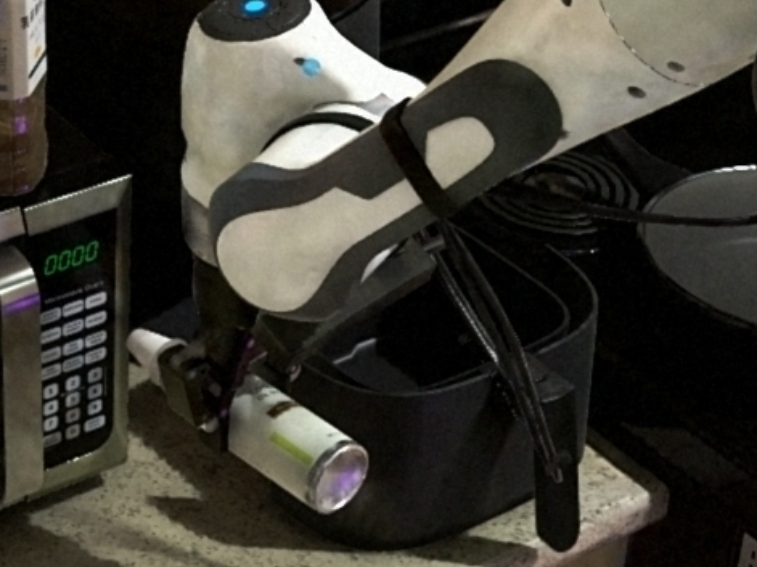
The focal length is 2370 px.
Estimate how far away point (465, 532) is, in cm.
179.4
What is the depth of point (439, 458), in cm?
173.8
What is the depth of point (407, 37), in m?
2.143
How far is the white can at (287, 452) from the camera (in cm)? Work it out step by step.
True size ≈ 5.2 cm
Endpoints: (271, 478), (313, 414)
Size in the image = sqrt((313 - 271)^2 + (478 - 414)^2) = 77 px
Depth = focal length * true size / size in the image = 2370 * 5.2 / 77 = 160.1 cm
